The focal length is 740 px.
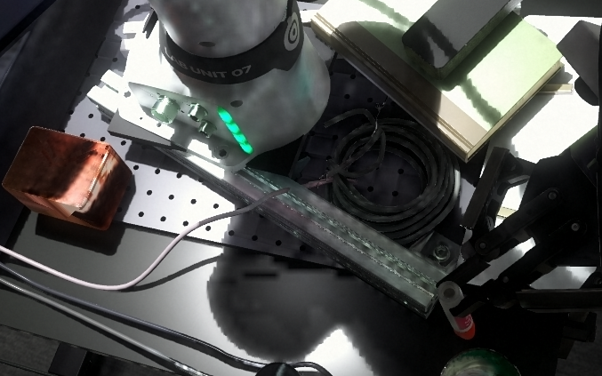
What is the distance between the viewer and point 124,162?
0.78 metres

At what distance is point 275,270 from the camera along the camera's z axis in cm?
74.0

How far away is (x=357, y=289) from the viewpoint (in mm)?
718

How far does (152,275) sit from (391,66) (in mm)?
320

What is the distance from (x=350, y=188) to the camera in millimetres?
737

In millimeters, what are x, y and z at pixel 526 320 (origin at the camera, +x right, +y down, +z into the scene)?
(209, 123, 678)

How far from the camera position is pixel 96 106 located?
0.83 m

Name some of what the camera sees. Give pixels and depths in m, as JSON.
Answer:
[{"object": "copper-coloured box", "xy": [87, 185], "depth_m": 0.728}, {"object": "dark grey cable coil", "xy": [374, 128], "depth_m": 0.758}]

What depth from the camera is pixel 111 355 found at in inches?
28.78

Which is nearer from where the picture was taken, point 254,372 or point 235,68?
point 235,68

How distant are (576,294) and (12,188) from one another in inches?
21.37

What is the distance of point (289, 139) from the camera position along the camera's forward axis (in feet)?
2.41

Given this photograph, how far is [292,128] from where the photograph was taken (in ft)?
2.38

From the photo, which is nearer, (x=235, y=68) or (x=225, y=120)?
(x=235, y=68)

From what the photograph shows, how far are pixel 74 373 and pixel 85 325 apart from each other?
2.989 ft

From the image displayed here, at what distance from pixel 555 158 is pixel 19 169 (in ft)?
1.70

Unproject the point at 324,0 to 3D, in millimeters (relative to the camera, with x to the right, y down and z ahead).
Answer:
(27, -218, 874)

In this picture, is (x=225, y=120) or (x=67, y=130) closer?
(x=225, y=120)
